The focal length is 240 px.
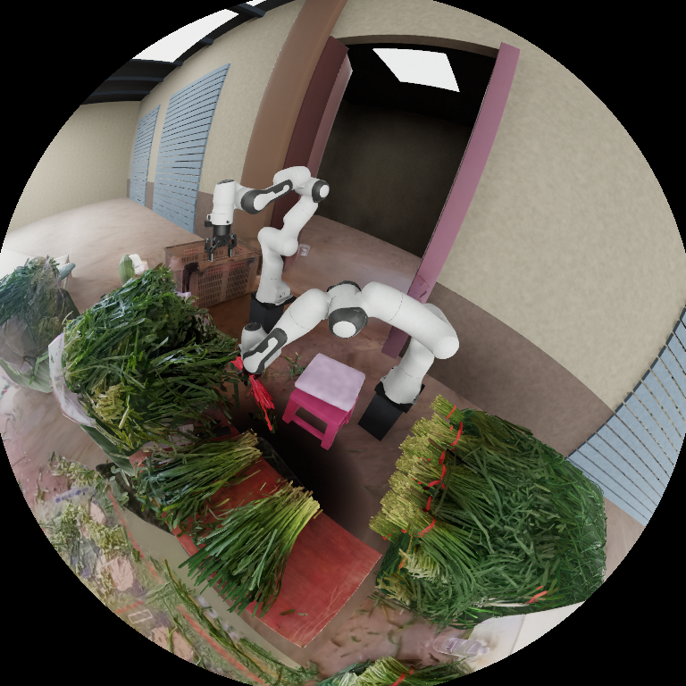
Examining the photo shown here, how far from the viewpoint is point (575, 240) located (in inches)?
31.33

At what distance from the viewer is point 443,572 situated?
43.6 cm

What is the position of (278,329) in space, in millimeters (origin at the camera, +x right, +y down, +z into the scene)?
(-213, -46, 784)

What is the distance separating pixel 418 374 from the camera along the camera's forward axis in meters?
0.879

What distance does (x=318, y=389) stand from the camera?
0.938 meters

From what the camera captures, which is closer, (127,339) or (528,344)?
(127,339)

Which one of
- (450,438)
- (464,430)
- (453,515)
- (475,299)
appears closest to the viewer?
(453,515)

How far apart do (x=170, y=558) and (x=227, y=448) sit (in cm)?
49.9

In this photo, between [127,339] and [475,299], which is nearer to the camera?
[127,339]

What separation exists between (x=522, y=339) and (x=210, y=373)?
60.02 inches

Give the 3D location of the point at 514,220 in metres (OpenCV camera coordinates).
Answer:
(0.923, -0.659, 0.967)

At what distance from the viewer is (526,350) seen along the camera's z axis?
1.175 metres

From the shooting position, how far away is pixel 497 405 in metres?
1.393

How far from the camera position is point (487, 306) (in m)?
1.245

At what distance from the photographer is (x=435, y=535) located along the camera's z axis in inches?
19.52

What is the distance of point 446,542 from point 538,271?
1.334 meters

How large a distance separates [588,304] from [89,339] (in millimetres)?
2099
